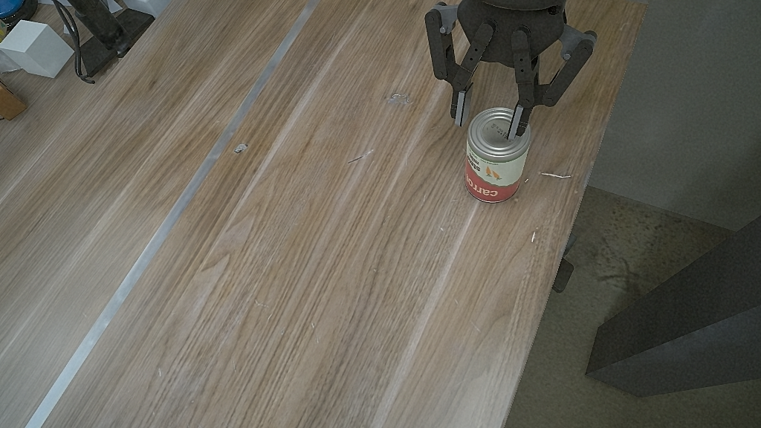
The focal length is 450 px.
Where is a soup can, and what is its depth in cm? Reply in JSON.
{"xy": [501, 168], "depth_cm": 47.3}
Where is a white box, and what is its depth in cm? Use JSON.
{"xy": [23, 43], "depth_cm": 76.4}
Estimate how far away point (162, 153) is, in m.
0.653
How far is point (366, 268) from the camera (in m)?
0.535
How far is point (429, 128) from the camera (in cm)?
60.5
